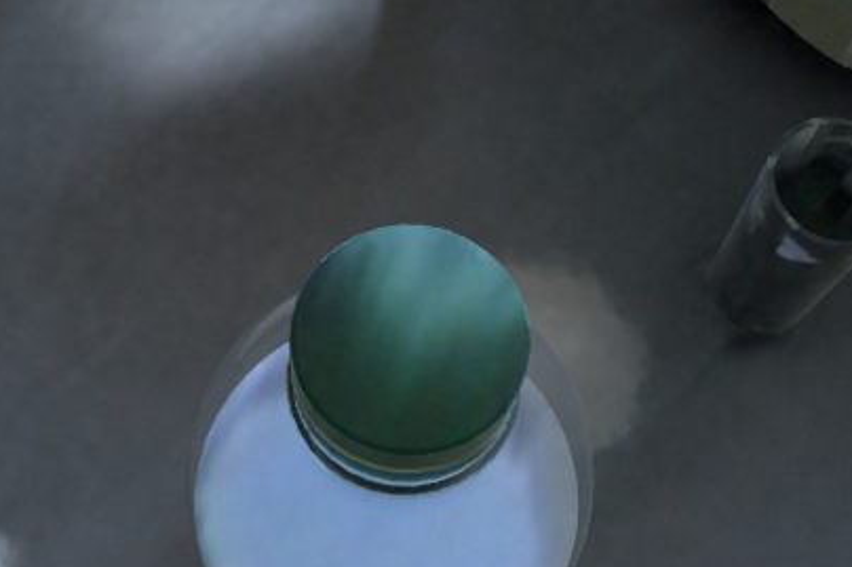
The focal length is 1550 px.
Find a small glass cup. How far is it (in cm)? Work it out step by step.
Position in the image: (808, 205)
Edge pixels: (757, 180), (848, 271)
Size in the image = √((848 - 757)² + (271 - 180)²) = 129 px
Actual size ≈ 3.4 cm
Depth = focal length × actual size / size in the image = 1550 × 3.4 / 129 = 40.9 cm
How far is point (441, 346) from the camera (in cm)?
19.7
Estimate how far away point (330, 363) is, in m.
0.20
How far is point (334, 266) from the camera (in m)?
0.20
